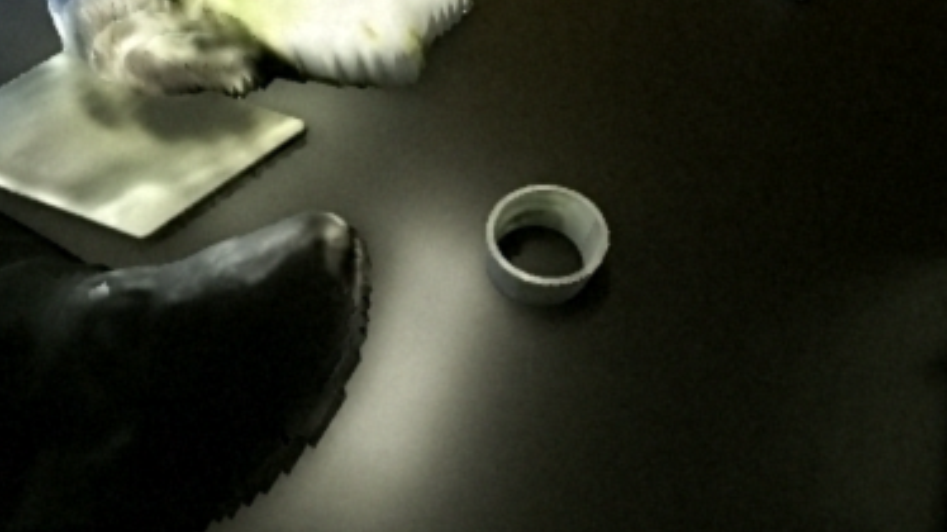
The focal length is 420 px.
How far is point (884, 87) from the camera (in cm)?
40.8
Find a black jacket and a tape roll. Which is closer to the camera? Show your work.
Black jacket: at (13, 416), depth: about 27.5 cm
Tape roll: at (570, 214), depth: about 33.8 cm
Compare the depths: 27.5 < 33.8
Closer to the camera: black jacket
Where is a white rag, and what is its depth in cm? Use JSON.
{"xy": [89, 16], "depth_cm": 41.6}
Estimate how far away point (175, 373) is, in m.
0.293
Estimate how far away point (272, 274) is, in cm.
31.1
